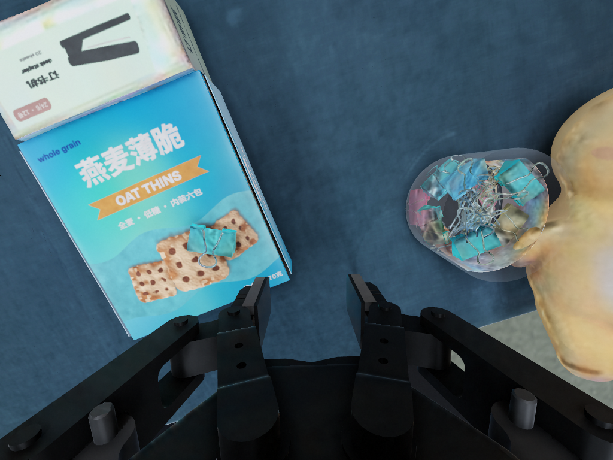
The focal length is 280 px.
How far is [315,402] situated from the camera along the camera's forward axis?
68 millimetres

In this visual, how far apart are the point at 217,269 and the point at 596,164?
28.2 cm

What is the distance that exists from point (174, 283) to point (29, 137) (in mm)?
136

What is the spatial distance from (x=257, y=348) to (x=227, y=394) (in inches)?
0.77

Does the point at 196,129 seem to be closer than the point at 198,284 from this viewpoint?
Yes

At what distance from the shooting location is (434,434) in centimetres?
5.9

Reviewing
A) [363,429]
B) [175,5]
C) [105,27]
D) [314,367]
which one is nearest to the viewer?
[363,429]

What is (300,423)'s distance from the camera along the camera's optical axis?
0.204 feet

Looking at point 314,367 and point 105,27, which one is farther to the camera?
point 105,27

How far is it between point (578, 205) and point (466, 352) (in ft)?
0.677

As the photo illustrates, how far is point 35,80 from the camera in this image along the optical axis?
17.6cm

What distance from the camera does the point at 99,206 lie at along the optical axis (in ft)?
0.651

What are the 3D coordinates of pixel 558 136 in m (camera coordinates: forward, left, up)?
(0.227, -0.204, 0.076)

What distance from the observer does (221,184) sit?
0.201 m

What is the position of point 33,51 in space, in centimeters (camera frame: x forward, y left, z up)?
(17.3, 16.9, 11.1)

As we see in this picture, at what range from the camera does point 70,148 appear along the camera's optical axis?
0.623 feet

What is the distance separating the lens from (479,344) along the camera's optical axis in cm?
8.7
